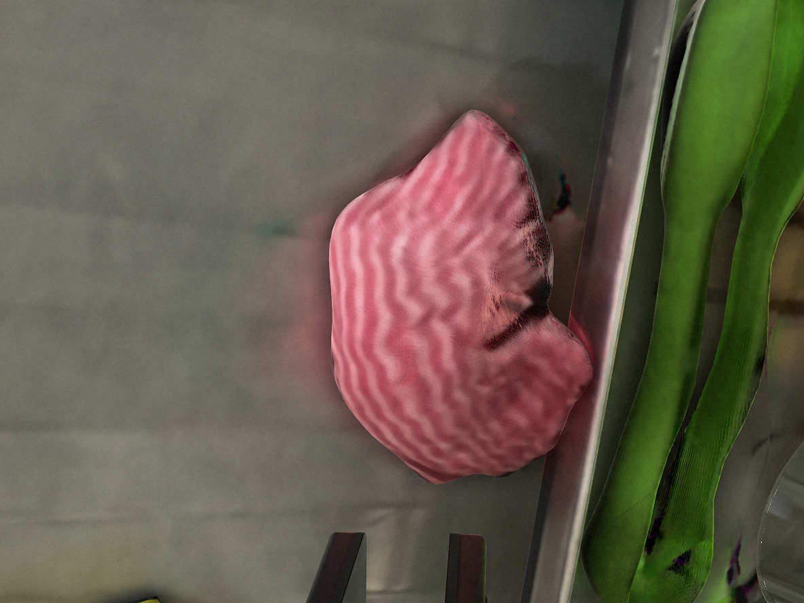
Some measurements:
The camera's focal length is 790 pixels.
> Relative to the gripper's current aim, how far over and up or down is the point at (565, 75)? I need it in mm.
right 43 mm and up 116 mm
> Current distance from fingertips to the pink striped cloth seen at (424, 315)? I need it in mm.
80 mm
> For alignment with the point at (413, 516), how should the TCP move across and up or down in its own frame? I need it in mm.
left 7 mm and down 35 mm
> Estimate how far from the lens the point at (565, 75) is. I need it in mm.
266 mm
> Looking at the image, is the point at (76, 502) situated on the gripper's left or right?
left
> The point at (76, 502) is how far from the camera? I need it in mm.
229 mm
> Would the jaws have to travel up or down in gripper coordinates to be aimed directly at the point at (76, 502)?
down
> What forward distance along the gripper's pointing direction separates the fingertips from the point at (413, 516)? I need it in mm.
114 mm
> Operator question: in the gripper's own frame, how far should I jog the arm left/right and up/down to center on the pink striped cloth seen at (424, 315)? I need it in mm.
left 1 mm and up 44 mm
